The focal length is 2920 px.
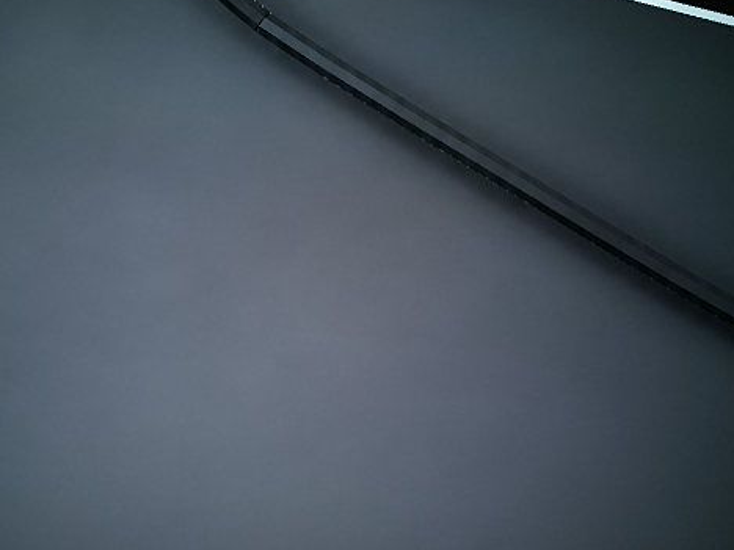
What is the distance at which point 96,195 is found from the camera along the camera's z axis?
28.27 inches

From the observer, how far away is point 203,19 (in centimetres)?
73.6

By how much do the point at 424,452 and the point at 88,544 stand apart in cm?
8.1

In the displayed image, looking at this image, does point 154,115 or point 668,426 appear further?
point 154,115

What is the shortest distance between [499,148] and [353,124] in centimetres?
3.7

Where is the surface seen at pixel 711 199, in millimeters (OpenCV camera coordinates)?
(82, -18, 696)

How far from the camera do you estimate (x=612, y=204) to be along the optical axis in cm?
69.9

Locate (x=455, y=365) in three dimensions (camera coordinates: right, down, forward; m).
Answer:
(0.021, 0.021, 0.686)

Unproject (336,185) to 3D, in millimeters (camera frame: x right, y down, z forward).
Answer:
(-7, -22, 711)

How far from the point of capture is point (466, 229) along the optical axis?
0.701m

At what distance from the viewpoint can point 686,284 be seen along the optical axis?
67.7 cm

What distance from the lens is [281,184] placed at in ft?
2.338

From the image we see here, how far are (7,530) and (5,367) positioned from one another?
0.137 ft

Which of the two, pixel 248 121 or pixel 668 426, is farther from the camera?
pixel 248 121

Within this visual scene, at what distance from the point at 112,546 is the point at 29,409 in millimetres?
41

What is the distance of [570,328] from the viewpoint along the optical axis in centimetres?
68.6

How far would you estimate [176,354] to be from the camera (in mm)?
697

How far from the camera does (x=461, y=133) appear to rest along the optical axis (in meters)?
0.701

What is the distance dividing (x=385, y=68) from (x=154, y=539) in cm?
13.3

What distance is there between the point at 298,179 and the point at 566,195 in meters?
0.066
